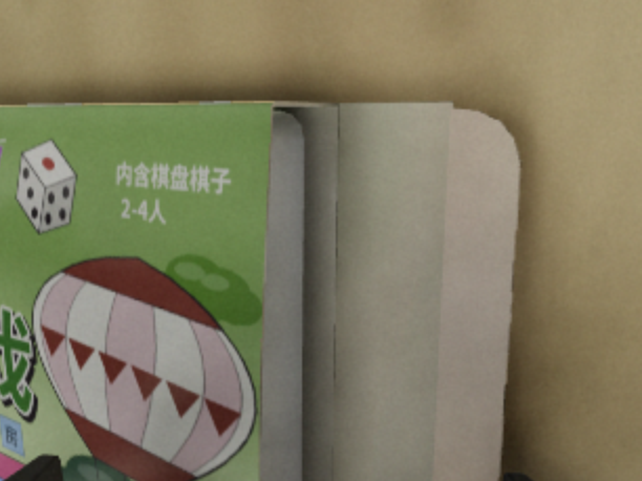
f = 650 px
Please determine whether the surface at (24,326) is closer to the camera than the surface at (223,227).
no
How far away does the surface at (401,95) sit from the point where this was shot, in millimetres?
111
please estimate depth for the surface at (523,454)
(Unit: millimetres)
111
